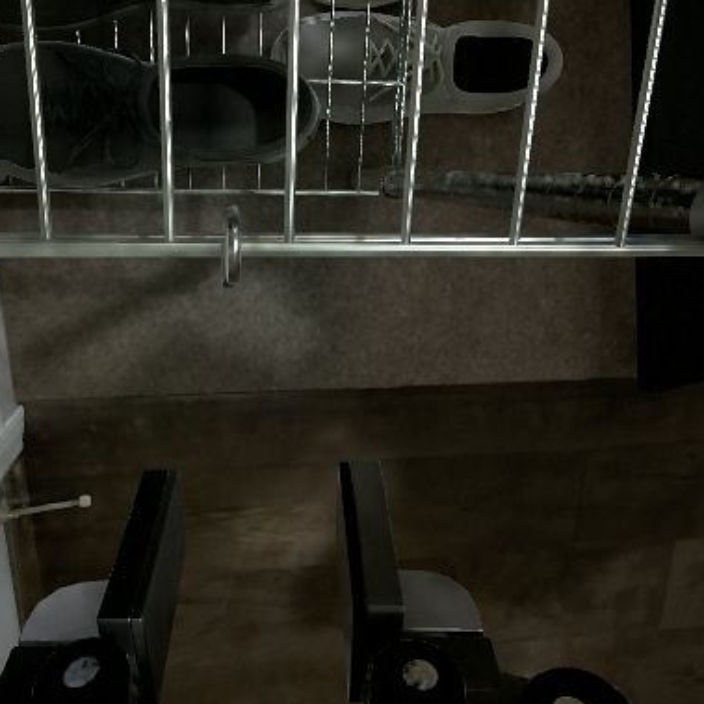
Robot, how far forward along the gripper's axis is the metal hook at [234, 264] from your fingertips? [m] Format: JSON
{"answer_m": 0.053}

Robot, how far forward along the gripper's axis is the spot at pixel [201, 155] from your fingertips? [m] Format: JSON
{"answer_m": 0.403}

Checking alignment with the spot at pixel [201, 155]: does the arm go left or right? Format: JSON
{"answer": "left"}

